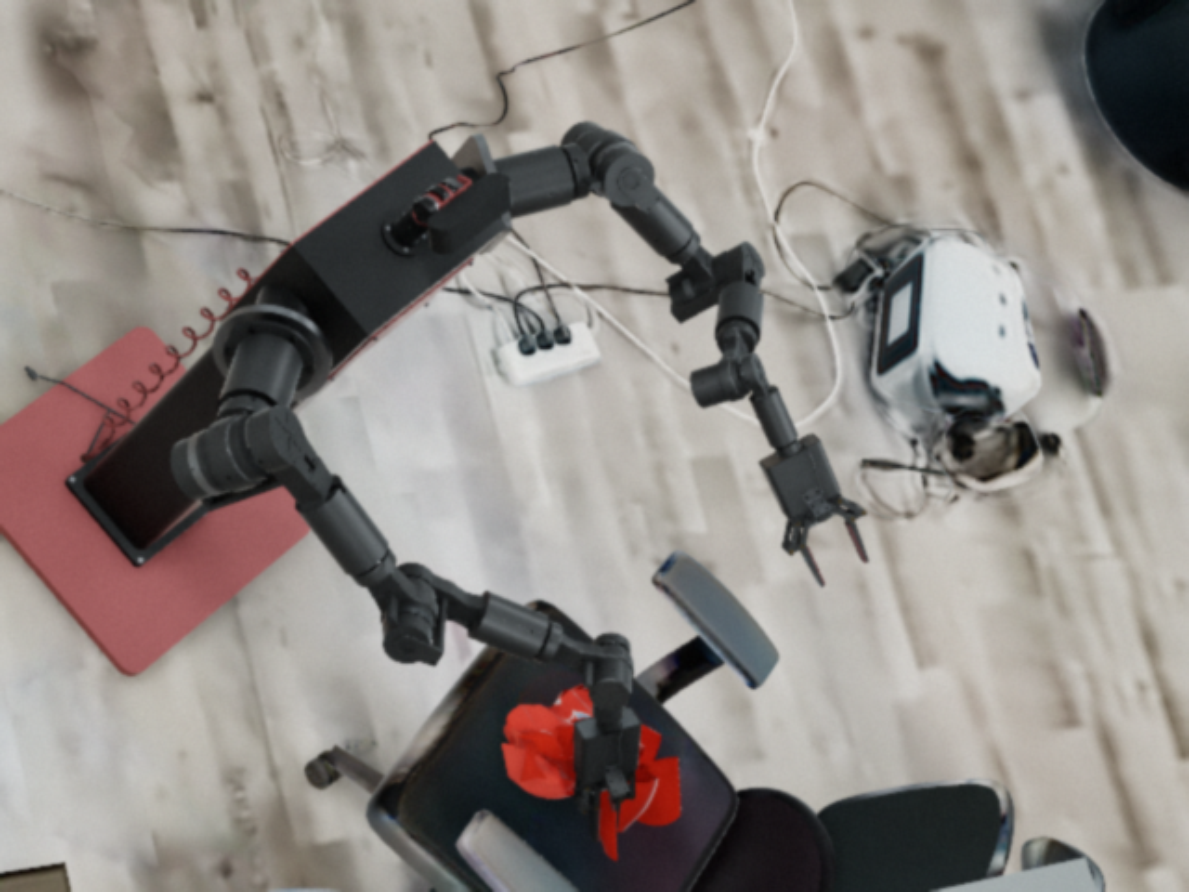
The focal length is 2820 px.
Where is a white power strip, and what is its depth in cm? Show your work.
Location: (554, 350)
Edges: (542, 331), (555, 375)
Size in the image = sqrt((555 - 542)^2 + (375 - 331)^2) = 46 px
Physical size: about 8.8 cm
Depth = focal length * physical size / size in the image = 2820 * 8.8 / 46 = 539.5 cm
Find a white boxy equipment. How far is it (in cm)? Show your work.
Location: (965, 296)
Edges: (952, 417), (972, 245)
Size in the image = sqrt((972 - 952)^2 + (417 - 245)^2) = 173 px
Physical size: about 35.4 cm
Depth = focal length * physical size / size in the image = 2820 * 35.4 / 173 = 577.0 cm
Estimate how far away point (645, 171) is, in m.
4.221
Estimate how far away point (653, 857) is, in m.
4.511
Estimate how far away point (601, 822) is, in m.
4.273
